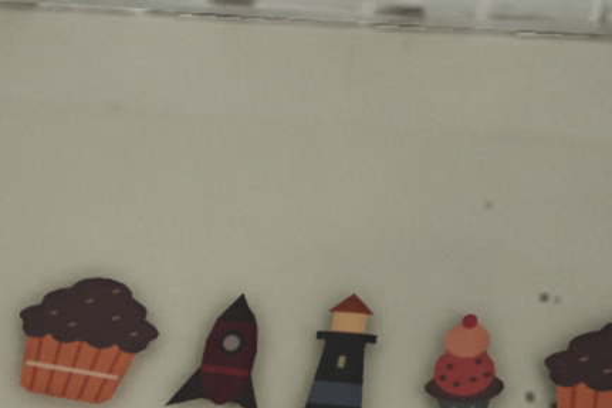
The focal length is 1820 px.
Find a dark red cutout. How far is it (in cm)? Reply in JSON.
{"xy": [225, 376], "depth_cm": 62.6}
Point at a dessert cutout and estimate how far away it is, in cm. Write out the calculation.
Pixel: (457, 370)
Edges: (434, 369), (496, 395)
Apparent span = √((496 − 434)² + (395 − 369)²) = 67 px
Real span ≈ 2.2 cm
Distance from the camera = focal length × real span / apparent span = 1820 × 2.2 / 67 = 59.8 cm
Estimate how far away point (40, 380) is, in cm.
63.7
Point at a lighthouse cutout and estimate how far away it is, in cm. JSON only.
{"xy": [328, 388], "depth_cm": 61.7}
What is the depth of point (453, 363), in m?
0.613
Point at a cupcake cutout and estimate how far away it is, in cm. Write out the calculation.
Pixel: (100, 323)
Edges: (26, 340), (153, 340)
Apparent span = 153 − 26 = 127 px
Real span ≈ 4.5 cm
Distance from the camera = focal length × real span / apparent span = 1820 × 4.5 / 127 = 64.5 cm
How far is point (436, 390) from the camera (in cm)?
61.0
